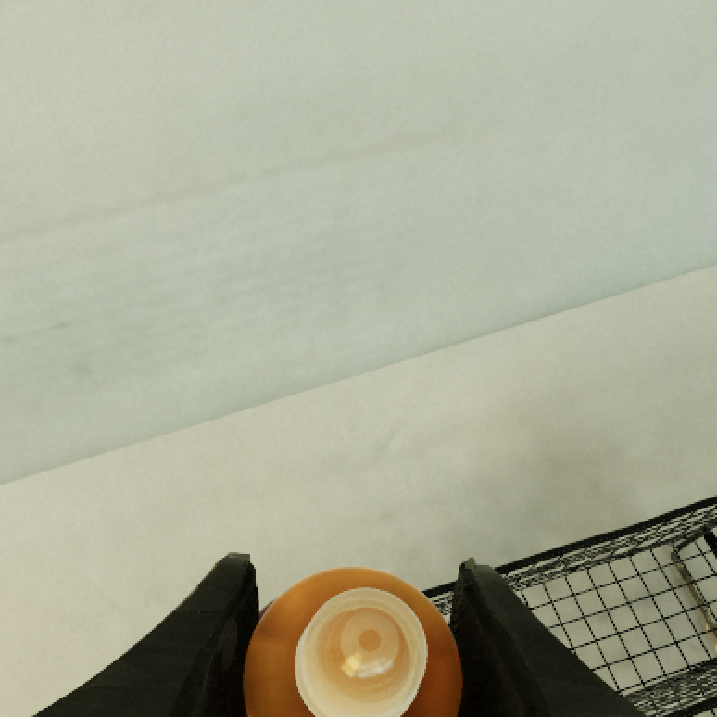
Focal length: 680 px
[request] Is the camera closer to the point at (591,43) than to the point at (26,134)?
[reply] nope
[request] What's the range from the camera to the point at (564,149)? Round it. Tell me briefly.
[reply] About 36 centimetres from the camera.
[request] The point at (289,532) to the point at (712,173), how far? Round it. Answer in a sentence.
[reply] My estimate is 33 centimetres.
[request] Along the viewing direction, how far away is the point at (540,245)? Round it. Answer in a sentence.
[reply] Its depth is about 42 centimetres.
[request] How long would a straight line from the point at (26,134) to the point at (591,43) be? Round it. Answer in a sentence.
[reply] It comes to 23 centimetres.
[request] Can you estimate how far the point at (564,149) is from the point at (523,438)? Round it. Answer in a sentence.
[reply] I get 18 centimetres.
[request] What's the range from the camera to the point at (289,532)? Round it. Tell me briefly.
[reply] Approximately 41 centimetres.
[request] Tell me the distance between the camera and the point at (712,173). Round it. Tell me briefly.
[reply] Maybe 42 centimetres.
